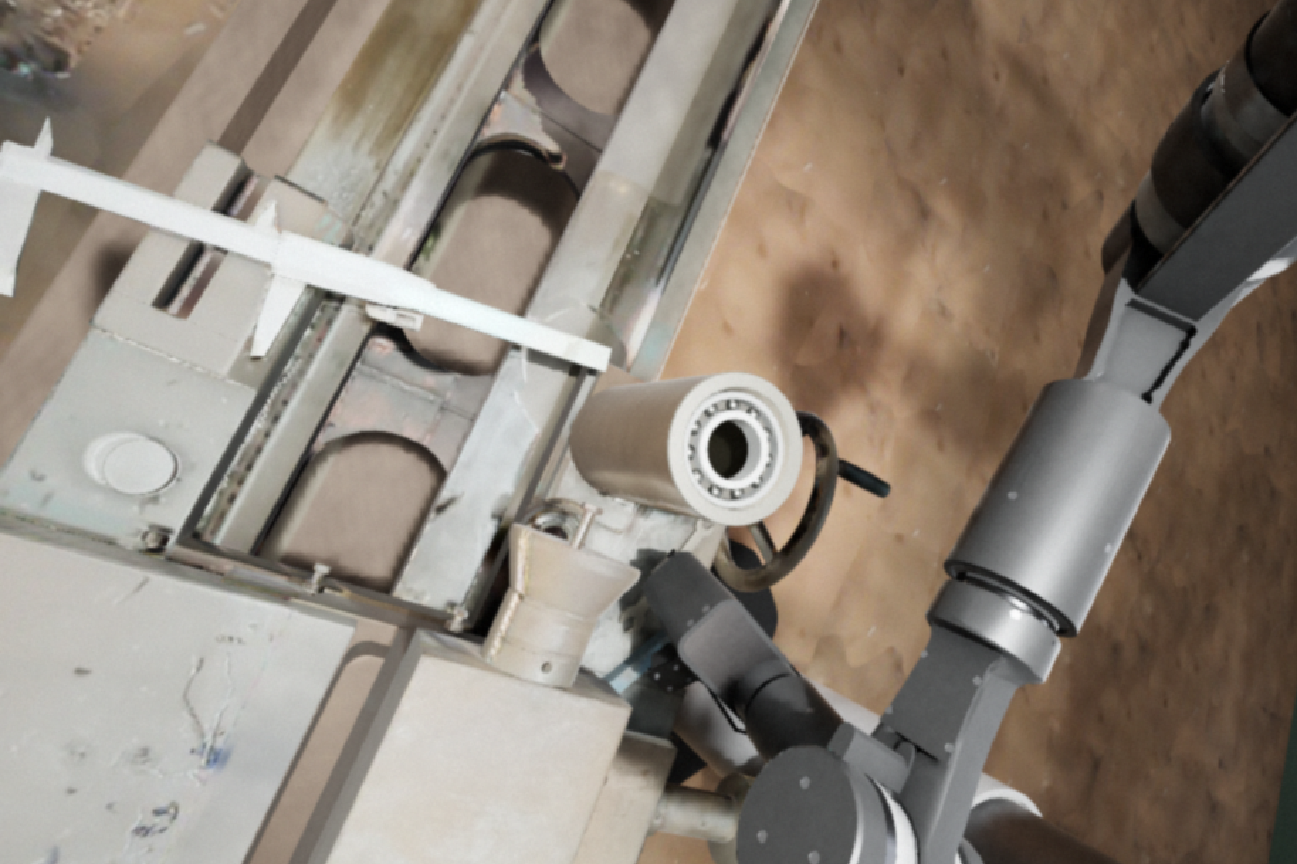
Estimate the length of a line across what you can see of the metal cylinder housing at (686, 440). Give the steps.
Actual span: about 8.4 cm
Opposite edges: (686, 377), (686, 516)
Apparent span = 516 - 377 = 139 px
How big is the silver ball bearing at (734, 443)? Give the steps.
Actual span: about 7.0 cm
Opposite edges: (734, 391), (734, 509)
Apparent span = 509 - 391 = 118 px
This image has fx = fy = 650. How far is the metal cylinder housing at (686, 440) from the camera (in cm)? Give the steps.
Distance from the camera = focal length * actual span / apparent span = 650 * 8.4 / 139 = 39.3 cm
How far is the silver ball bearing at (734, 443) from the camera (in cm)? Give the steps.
Distance from the camera = focal length * actual span / apparent span = 650 * 7.0 / 118 = 38.6 cm
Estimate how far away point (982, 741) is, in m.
0.26
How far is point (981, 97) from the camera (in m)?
1.82
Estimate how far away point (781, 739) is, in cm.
34.0
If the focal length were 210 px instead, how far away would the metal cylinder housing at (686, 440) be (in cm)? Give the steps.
Distance from the camera = focal length * actual span / apparent span = 210 * 8.4 / 139 = 12.7 cm
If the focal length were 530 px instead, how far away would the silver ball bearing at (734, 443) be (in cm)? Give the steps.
Distance from the camera = focal length * actual span / apparent span = 530 * 7.0 / 118 = 31.4 cm
